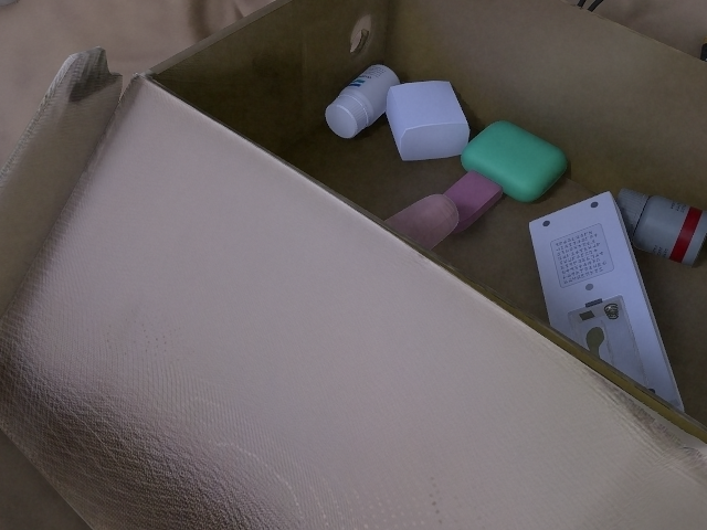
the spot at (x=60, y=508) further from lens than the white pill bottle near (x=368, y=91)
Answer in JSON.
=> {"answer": false}
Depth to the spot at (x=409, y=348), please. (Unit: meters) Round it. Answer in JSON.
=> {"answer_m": 0.27}
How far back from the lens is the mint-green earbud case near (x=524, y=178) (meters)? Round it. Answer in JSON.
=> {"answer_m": 0.42}
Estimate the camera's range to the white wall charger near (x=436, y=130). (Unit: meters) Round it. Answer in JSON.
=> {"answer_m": 0.44}
